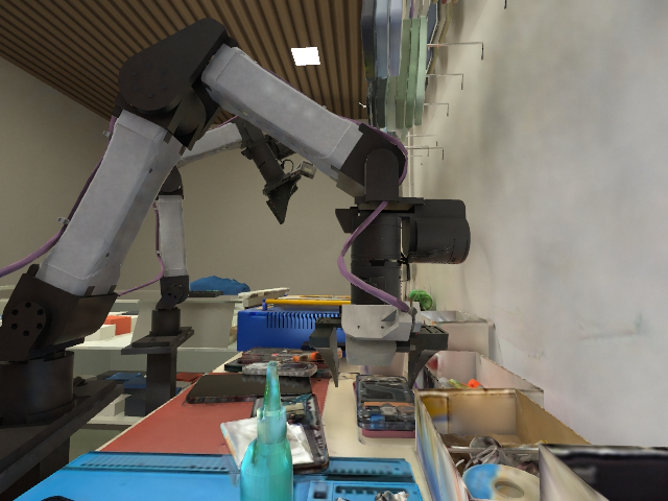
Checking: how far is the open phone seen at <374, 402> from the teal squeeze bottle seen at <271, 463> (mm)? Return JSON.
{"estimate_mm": 206}
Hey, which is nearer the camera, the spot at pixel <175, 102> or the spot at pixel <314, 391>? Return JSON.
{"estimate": "spot at pixel <175, 102>"}
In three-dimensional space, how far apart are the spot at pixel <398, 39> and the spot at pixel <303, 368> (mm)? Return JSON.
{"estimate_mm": 426}
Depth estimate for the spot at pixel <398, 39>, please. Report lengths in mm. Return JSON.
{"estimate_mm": 304}
